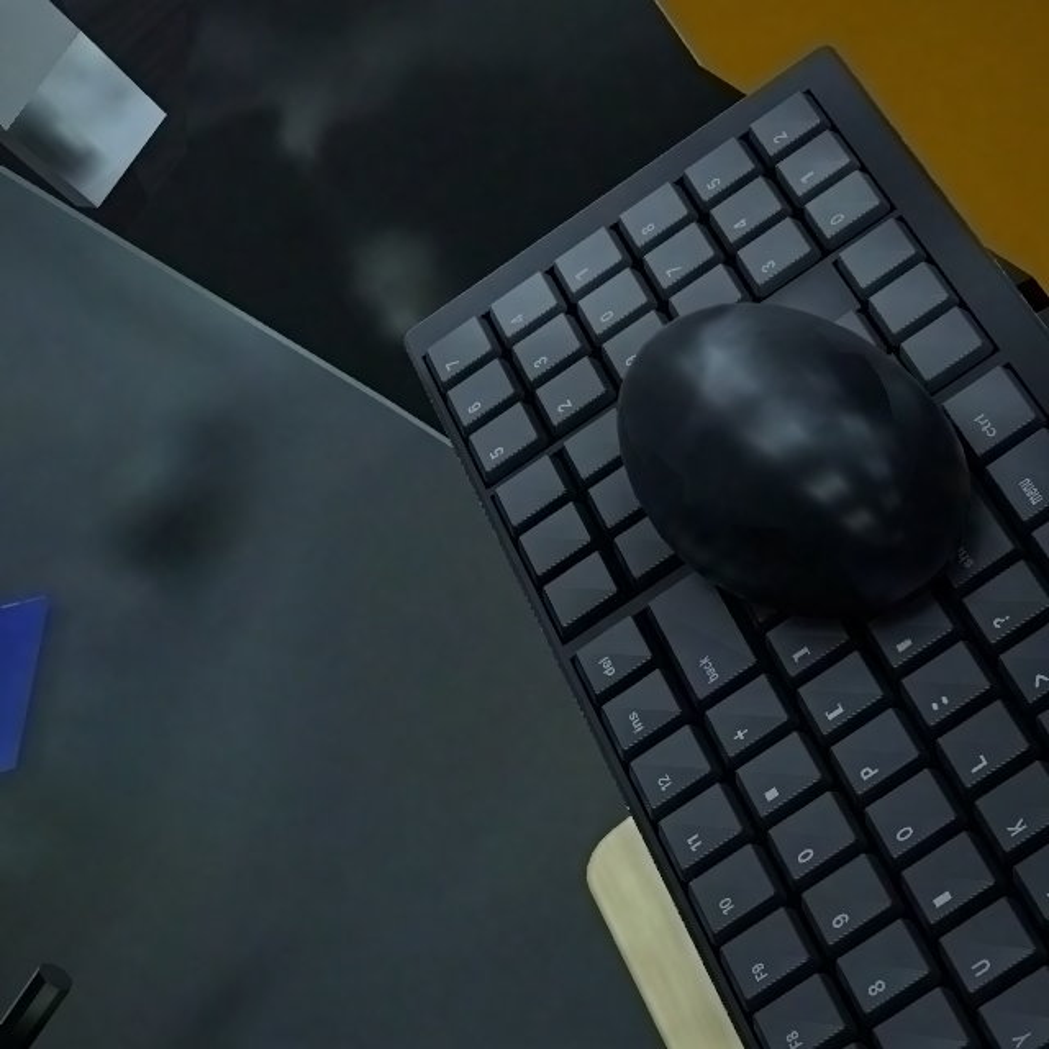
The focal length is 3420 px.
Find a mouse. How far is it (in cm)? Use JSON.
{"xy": [803, 422], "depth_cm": 69.5}
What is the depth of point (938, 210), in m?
0.772
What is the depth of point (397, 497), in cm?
94.4
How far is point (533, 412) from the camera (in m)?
0.801
